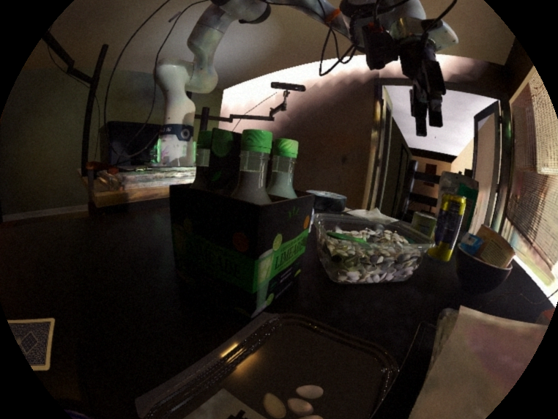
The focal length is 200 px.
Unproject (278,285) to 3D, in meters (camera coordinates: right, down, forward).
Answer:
(0.000, 0.077, 0.196)

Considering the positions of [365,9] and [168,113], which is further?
[168,113]

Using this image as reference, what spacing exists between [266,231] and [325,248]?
0.140 meters

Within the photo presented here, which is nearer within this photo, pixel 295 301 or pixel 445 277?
pixel 295 301

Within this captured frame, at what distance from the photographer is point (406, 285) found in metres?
0.245

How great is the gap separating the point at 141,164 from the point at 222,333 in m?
1.121

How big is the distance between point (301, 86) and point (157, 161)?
73.1cm

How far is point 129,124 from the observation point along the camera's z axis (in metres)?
0.777

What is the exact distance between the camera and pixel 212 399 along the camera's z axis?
0.082m

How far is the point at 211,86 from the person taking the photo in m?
0.615

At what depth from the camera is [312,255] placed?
1.081 feet

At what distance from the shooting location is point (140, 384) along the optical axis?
0.252 ft

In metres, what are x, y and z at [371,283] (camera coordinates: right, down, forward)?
(0.131, 0.104, 0.253)

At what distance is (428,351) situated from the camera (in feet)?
0.293

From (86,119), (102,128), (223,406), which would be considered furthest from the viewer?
(102,128)

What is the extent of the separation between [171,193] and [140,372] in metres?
0.164

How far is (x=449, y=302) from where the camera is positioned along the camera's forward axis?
193mm
